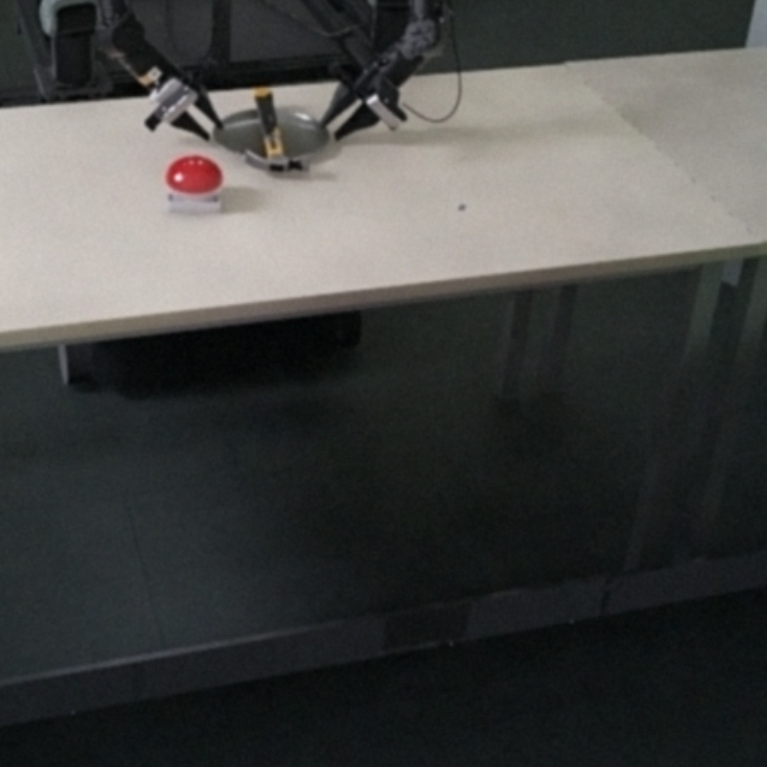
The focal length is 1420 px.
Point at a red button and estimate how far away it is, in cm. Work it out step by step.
Pixel: (198, 174)
Opposite edges: (192, 211), (195, 155)
Size in pixels = sqrt((195 - 192)**2 + (211 - 155)**2) = 56 px
Actual size ~ 8.7 cm
Distance from the camera = focal length * actual size / size in pixels = 1420 * 8.7 / 56 = 220.6 cm
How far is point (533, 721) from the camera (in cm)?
231.0
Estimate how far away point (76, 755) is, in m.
2.219
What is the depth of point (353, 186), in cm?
229.6
